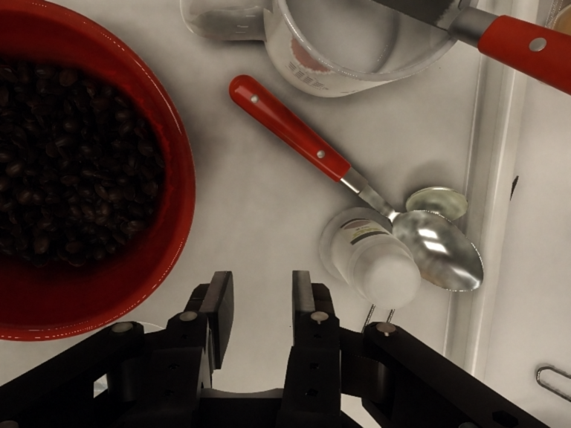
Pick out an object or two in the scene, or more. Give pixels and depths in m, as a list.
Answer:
- spoon (415, 229): 0.276 m
- white bottle (364, 258): 0.218 m

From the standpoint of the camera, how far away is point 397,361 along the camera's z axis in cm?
10.8

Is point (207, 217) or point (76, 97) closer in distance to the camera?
point (76, 97)

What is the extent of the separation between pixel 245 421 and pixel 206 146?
192 mm

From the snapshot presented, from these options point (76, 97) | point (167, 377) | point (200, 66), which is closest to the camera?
point (167, 377)

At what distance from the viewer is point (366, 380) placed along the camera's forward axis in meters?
0.120

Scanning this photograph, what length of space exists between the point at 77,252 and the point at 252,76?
0.144 metres

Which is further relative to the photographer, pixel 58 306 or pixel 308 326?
pixel 58 306

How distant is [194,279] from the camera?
27.3cm

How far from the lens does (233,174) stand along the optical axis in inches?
10.32

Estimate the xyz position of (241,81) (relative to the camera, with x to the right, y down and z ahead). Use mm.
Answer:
(-25, -76, 243)

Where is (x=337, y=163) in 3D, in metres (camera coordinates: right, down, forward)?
(0.031, -0.031, 0.255)

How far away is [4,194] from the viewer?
0.770 feet

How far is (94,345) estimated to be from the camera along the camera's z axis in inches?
4.54

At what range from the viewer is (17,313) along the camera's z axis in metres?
0.222

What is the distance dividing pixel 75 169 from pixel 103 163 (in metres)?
0.024

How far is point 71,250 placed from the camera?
9.46 inches

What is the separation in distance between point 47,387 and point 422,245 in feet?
0.759
